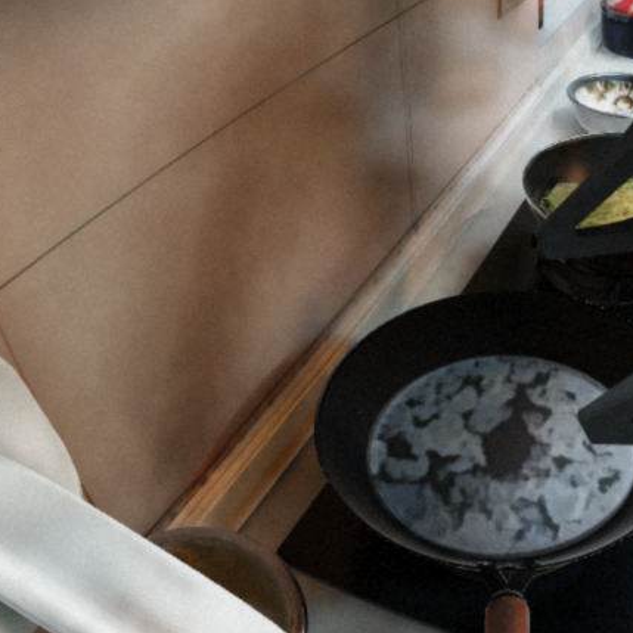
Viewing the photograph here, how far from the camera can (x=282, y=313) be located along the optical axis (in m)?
0.776

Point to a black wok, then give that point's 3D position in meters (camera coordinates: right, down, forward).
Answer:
(437,443), at (0.111, 0.119, 0.669)

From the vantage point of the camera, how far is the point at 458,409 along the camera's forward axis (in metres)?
0.698

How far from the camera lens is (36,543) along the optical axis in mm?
84

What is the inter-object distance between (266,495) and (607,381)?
1.231ft

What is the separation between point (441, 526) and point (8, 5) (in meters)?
0.511

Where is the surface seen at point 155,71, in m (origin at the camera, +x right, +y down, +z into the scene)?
(-0.125, -0.183, 0.527)

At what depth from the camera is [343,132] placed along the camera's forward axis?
787 millimetres

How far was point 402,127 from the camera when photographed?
909mm

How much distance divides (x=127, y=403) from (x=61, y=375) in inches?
3.31

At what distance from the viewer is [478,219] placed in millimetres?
1138

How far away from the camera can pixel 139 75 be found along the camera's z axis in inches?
20.26

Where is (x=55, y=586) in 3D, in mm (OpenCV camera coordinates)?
(-32, 33, 82)

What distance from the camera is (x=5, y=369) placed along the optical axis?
119 millimetres
